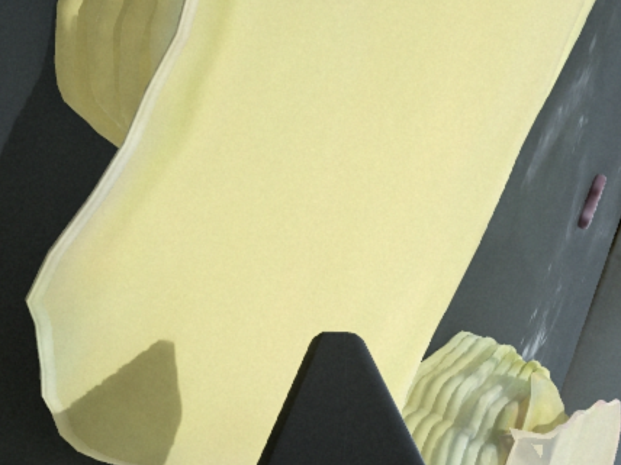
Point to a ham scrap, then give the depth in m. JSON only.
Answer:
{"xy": [592, 199], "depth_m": 0.404}

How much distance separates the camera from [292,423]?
8.6 cm

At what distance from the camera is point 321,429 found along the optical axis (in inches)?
3.35

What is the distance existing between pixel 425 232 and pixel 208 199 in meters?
0.075

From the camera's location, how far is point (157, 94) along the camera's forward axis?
4.11 inches

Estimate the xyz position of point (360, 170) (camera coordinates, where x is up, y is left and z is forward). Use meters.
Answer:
(0.009, -0.007, 0.153)

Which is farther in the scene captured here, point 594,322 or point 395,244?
point 594,322

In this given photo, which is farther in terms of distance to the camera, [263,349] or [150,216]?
[263,349]

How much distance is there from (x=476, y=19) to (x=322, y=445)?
0.350 feet

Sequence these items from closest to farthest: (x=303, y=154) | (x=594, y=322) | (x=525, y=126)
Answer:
1. (x=303, y=154)
2. (x=525, y=126)
3. (x=594, y=322)

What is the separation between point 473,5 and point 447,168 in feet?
0.097

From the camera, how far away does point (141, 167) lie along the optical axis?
0.348 ft

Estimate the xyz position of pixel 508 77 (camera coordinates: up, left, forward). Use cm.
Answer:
(2.8, -3.6, 19.8)

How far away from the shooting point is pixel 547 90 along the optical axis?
22.4 centimetres

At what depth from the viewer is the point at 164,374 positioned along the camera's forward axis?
0.407ft

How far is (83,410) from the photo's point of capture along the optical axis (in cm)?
11.2

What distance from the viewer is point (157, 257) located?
0.114m
